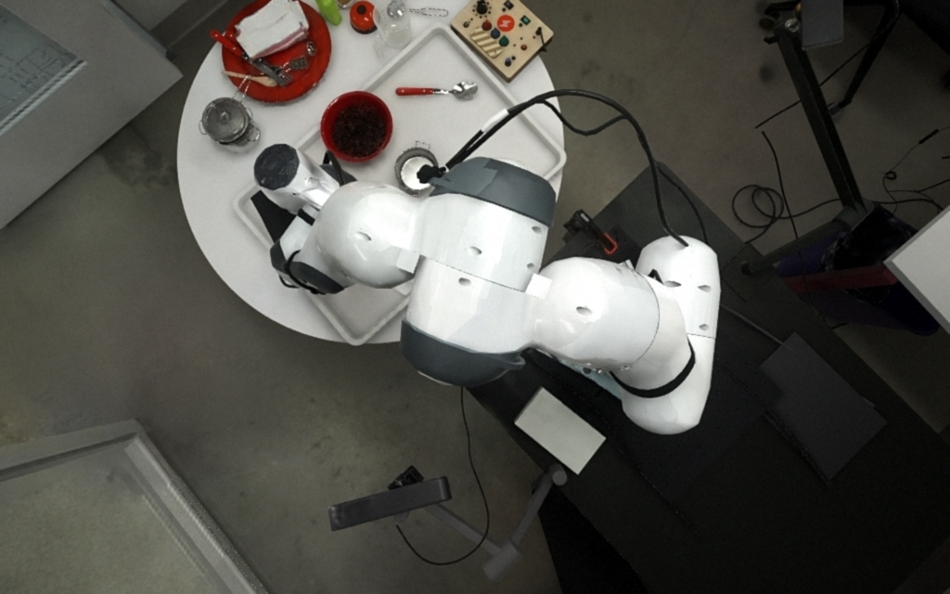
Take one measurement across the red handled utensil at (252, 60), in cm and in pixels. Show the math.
Real size: about 20.5 cm
Endpoints: (210, 31), (284, 83)
Apparent size = sqrt((284 - 210)^2 + (83 - 31)^2) = 90 px
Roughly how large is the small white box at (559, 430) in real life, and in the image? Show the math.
Real size: about 15.4 cm
Endpoints: (526, 403), (591, 456)
Apparent size = sqrt((591 - 526)^2 + (456 - 403)^2) = 84 px
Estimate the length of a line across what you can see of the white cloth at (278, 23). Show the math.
Real size: about 16.2 cm
Endpoints: (240, 44), (303, 11)
Apparent size = sqrt((303 - 240)^2 + (44 - 11)^2) = 71 px
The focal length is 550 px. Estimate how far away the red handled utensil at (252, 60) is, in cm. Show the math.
Depth = focal length * real size / apparent size = 550 * 20.5 / 90 = 125.3 cm
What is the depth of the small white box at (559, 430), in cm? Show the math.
Depth = focal length * real size / apparent size = 550 * 15.4 / 84 = 100.8 cm
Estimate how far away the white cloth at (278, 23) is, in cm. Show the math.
Depth = focal length * real size / apparent size = 550 * 16.2 / 71 = 125.5 cm
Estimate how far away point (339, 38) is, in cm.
130.8
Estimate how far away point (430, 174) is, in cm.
50.4
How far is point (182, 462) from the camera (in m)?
1.978
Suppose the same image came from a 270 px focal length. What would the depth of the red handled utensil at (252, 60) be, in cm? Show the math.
Depth = focal length * real size / apparent size = 270 * 20.5 / 90 = 61.5 cm
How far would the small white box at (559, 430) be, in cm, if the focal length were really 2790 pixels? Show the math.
Depth = focal length * real size / apparent size = 2790 * 15.4 / 84 = 511.5 cm
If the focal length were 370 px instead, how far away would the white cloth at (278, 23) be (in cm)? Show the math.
Depth = focal length * real size / apparent size = 370 * 16.2 / 71 = 84.4 cm
